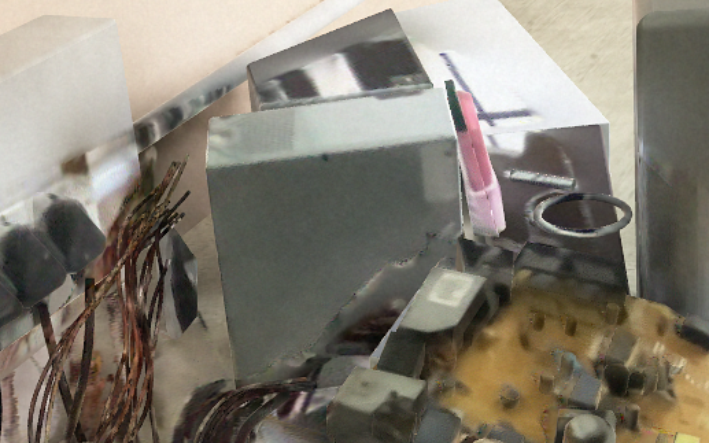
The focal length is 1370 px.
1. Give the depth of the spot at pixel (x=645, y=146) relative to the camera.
67.6 centimetres
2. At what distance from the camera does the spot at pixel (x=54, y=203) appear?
79.5 centimetres
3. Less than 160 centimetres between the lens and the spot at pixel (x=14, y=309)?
yep
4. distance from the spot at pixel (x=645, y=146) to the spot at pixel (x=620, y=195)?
39.4 centimetres
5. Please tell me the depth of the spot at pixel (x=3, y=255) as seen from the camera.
76.4 centimetres
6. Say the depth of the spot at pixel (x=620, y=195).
106.4 centimetres
